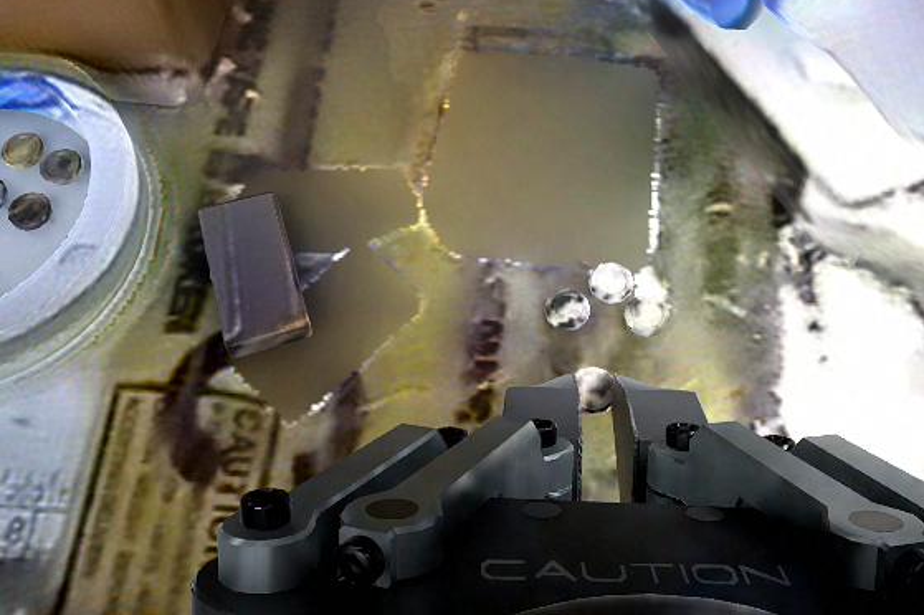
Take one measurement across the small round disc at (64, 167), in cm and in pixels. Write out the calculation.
Actual size ≈ 1.0 cm
Endpoints: (39, 167), (82, 167)
Apparent size = 82 - 39 = 43 px
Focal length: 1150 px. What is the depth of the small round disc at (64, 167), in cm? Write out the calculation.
Depth = focal length · actual size / apparent size = 1150 · 1.0 / 43 = 26.7 cm
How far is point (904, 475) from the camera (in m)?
0.137
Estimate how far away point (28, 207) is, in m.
0.279
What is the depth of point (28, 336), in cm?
25.2
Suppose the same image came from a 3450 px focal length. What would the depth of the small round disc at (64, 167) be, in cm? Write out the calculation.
Depth = focal length · actual size / apparent size = 3450 · 1.0 / 43 = 80.2 cm
